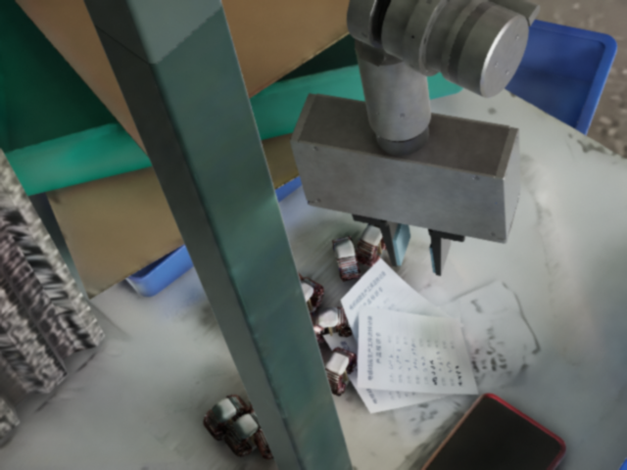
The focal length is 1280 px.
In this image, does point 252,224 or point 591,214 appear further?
point 591,214

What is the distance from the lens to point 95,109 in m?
1.15

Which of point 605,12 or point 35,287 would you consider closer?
point 35,287

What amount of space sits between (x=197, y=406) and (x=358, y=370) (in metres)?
0.14

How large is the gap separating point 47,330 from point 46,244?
3.80 inches

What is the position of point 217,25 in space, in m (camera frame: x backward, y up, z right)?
(-0.519, 0.085, -0.039)

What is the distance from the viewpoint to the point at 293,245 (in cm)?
110.5

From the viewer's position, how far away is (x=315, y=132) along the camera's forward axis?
89.1cm

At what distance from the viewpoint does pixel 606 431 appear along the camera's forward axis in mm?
978

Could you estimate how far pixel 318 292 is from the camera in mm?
1050

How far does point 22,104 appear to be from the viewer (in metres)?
1.17

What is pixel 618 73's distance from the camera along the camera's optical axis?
2.07m

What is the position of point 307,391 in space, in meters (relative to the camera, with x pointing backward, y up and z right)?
(-0.795, -0.097, -0.004)

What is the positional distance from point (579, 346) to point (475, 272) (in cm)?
10.7

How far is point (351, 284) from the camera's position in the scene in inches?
42.38

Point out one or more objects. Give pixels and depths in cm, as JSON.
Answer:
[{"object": "cardboard", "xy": [127, 233], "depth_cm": 107.9}, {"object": "inductor", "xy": [348, 262], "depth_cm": 105.2}, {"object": "white paper slips", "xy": [407, 337], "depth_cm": 102.5}]

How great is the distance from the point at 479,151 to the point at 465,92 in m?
0.32
